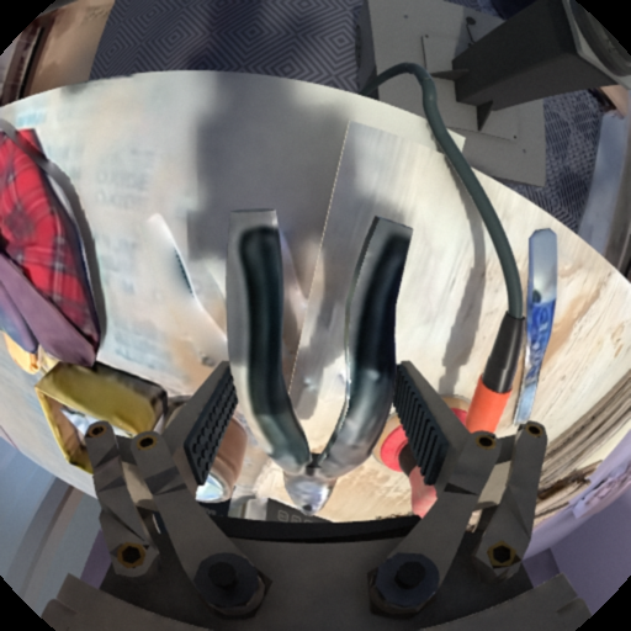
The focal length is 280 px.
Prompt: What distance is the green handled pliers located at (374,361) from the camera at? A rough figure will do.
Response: The depth is 11 centimetres.

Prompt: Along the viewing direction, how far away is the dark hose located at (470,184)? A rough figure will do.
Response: The depth is 14 centimetres.

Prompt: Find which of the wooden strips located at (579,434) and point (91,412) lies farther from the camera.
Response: Looks like the wooden strips located at (579,434).

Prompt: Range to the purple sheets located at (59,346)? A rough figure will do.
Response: Estimated at 20 centimetres.

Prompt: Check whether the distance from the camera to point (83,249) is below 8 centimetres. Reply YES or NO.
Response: NO

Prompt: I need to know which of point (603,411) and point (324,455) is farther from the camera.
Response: Point (603,411) lies farther out.

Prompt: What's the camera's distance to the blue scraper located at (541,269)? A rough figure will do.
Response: Looks like 18 centimetres.

